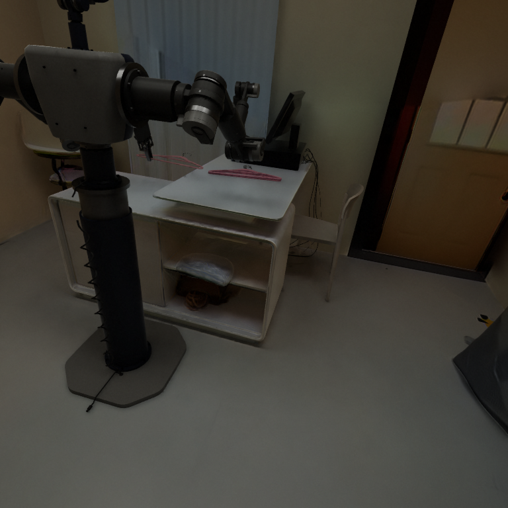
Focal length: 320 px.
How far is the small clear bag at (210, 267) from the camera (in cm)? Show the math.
Real size ≈ 29.0 cm
Edges: (180, 259), (233, 274)
Size in pixels = √((233 - 180)² + (274 - 259)²) = 55 px
Distance from the camera = focal length × real size / size in pixels = 320 × 29.0 / 55 = 168.7 cm
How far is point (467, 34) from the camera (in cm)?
192.4
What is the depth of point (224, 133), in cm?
109.5
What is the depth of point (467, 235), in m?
2.478
